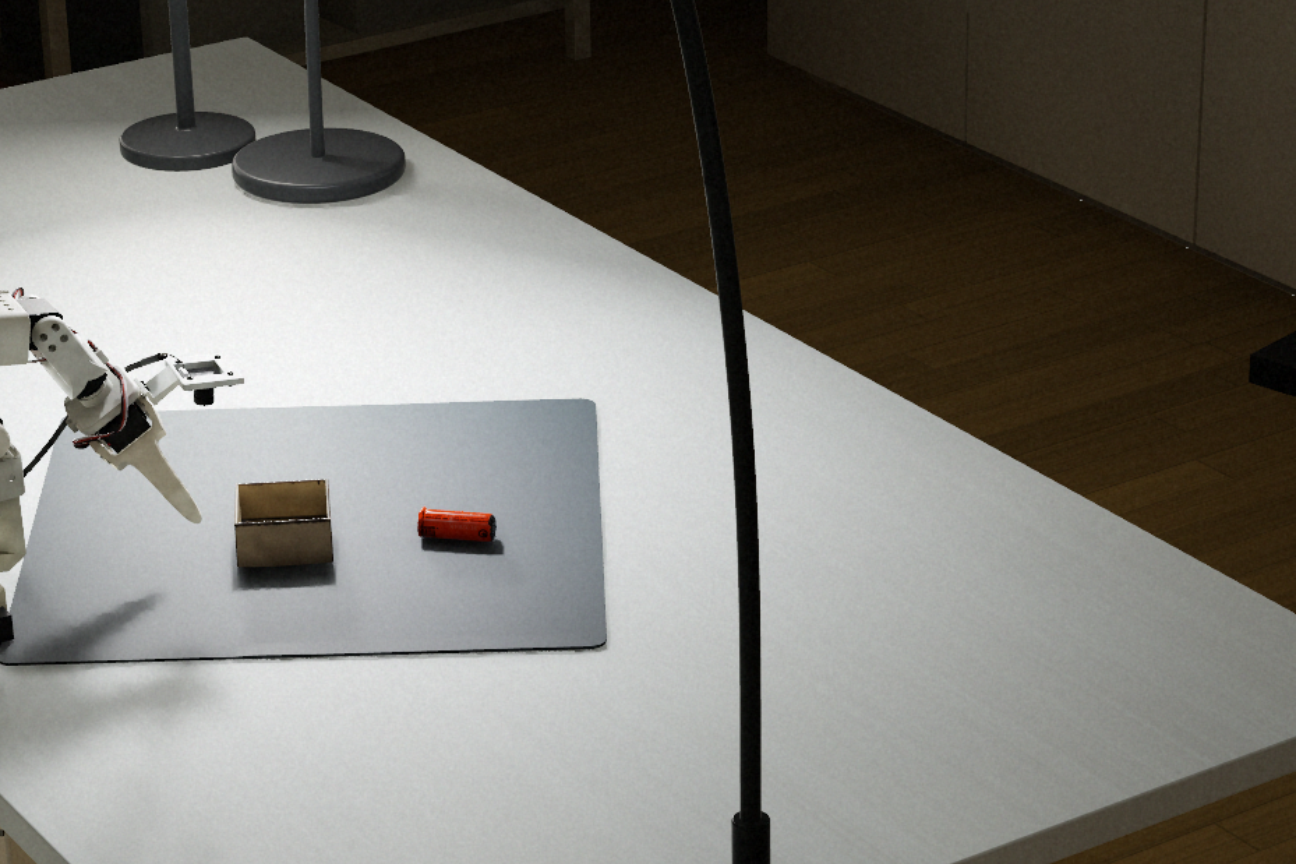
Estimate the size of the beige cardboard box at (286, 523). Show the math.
True span ≈ 6.4 cm
Endpoints: (234, 526), (330, 521)
Span in pixels = √((330 − 234)² + (526 − 521)²) = 96 px
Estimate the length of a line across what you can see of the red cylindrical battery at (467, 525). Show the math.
True span ≈ 5.4 cm
Endpoints: (418, 521), (496, 528)
Span in pixels = √((496 − 418)² + (528 − 521)²) = 78 px
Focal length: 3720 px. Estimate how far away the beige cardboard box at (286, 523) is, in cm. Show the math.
Depth = focal length × true span / span in pixels = 3720 × 6.4 / 96 = 248.0 cm
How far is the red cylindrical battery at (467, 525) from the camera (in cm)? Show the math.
Depth = focal length × true span / span in pixels = 3720 × 5.4 / 78 = 257.5 cm
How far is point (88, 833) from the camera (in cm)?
220.6
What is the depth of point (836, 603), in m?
2.45
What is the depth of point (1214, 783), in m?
2.25
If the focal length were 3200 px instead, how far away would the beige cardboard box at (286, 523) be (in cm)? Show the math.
Depth = focal length × true span / span in pixels = 3200 × 6.4 / 96 = 213.3 cm
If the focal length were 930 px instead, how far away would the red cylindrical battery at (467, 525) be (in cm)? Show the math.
Depth = focal length × true span / span in pixels = 930 × 5.4 / 78 = 64.4 cm
